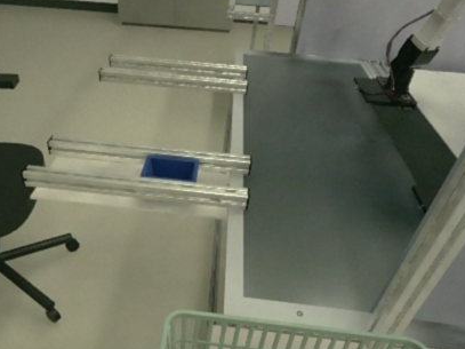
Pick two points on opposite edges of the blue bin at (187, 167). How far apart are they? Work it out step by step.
True size ≈ 11.0 cm
Opposite edges: (142, 165), (197, 171)
Size in pixels = √((197 - 142)² + (171 - 165)²) = 55 px
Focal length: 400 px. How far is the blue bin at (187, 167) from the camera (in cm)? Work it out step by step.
Depth = focal length × true size / size in pixels = 400 × 11.0 / 55 = 80.0 cm
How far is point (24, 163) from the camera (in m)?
1.37
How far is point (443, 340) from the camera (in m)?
0.56
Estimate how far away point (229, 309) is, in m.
0.58
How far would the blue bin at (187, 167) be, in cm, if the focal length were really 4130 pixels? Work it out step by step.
Depth = focal length × true size / size in pixels = 4130 × 11.0 / 55 = 826.0 cm
